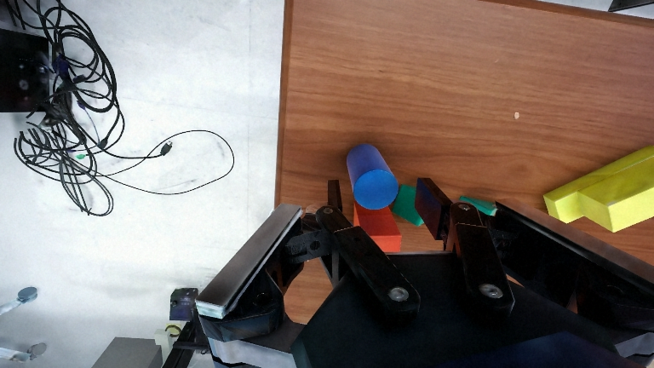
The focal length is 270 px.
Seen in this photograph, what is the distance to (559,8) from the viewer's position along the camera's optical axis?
0.189 meters

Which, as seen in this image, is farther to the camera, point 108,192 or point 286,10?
point 108,192

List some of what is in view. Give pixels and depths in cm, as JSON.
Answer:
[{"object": "long yellow block", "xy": [568, 201], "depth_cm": 23.3}, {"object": "blue cylinder", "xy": [364, 163], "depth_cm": 18.5}]

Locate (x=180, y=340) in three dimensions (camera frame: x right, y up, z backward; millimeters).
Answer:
(-675, -718, -1222)

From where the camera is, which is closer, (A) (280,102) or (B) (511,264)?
(B) (511,264)

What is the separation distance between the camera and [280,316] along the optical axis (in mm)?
77

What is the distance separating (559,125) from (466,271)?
0.219m

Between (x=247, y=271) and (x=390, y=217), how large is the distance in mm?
152

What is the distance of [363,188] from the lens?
0.175 metres

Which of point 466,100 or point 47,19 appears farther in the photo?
point 47,19

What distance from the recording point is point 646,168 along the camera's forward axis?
0.692ft

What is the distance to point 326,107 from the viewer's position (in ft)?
0.701

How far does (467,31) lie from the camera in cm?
19.3

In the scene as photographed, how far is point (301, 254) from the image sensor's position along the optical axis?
0.122 metres

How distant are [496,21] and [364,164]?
5.54 inches

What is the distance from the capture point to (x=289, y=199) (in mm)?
247

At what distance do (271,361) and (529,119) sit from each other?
0.833ft

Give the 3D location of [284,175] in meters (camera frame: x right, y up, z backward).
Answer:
(-0.038, 0.008, -0.237)
